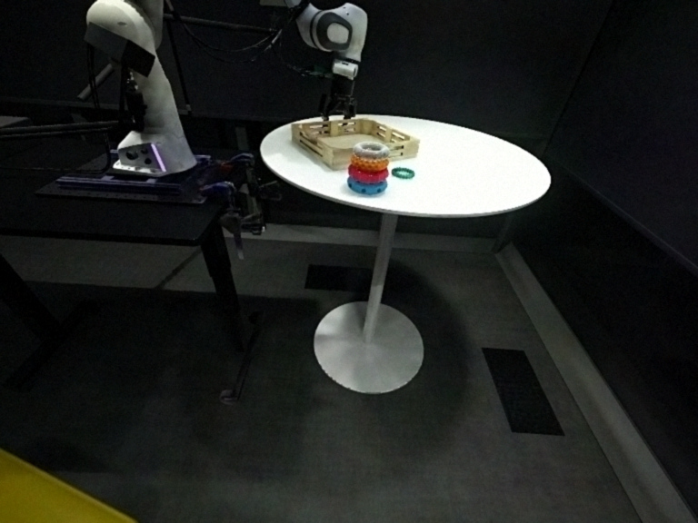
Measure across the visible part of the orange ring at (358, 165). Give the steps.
True size: about 8.5 cm
Opposite edges: (351, 161), (388, 165)
Size in the image = sqrt((388 - 351)^2 + (165 - 161)^2) = 37 px
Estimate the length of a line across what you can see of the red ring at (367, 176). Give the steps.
True size: about 9.2 cm
Opposite edges: (348, 172), (387, 176)
Size in the image = sqrt((387 - 348)^2 + (176 - 172)^2) = 39 px
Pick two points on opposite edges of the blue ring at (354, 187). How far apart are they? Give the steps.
True size: about 9.2 cm
Opposite edges: (348, 184), (387, 187)
Size in the image = sqrt((387 - 348)^2 + (187 - 184)^2) = 39 px
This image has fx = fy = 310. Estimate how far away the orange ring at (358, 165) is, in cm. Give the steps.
Distance = focal length * true size / size in the image = 310 * 8.5 / 37 = 71.2 cm
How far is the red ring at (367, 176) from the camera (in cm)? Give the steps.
Distance = focal length * true size / size in the image = 310 * 9.2 / 39 = 73.1 cm
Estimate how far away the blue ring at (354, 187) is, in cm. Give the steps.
Distance = focal length * true size / size in the image = 310 * 9.2 / 39 = 73.1 cm
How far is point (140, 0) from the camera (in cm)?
71.2
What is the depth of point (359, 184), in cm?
70.4
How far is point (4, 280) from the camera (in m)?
1.225
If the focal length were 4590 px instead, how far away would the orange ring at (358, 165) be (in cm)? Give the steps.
Distance = focal length * true size / size in the image = 4590 * 8.5 / 37 = 1054.5 cm
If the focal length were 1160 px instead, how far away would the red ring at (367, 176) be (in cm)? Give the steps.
Distance = focal length * true size / size in the image = 1160 * 9.2 / 39 = 273.6 cm
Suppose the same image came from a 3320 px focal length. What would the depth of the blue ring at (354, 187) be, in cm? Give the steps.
Distance = focal length * true size / size in the image = 3320 * 9.2 / 39 = 783.2 cm
